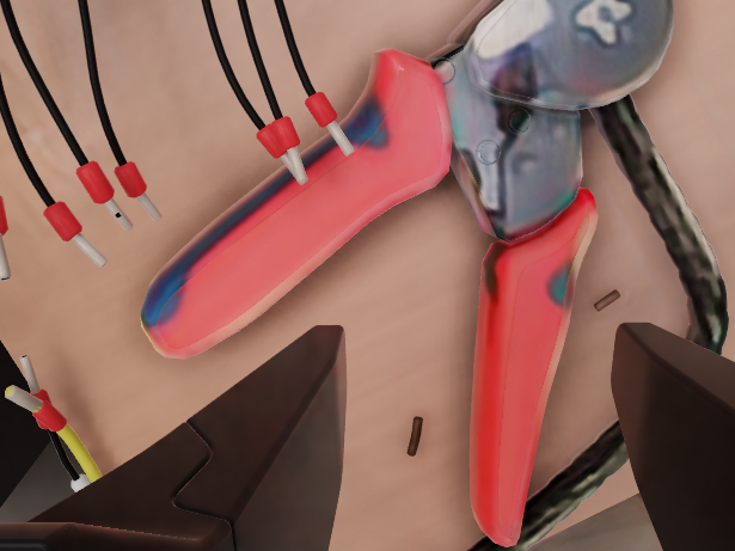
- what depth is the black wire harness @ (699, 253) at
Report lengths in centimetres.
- 23.4 centimetres
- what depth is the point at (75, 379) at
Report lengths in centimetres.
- 24.0 centimetres
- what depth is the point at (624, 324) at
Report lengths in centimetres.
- 10.2 centimetres
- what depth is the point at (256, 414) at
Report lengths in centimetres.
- 7.6 centimetres
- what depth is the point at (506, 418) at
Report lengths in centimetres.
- 23.2 centimetres
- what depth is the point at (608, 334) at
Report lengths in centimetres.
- 25.1 centimetres
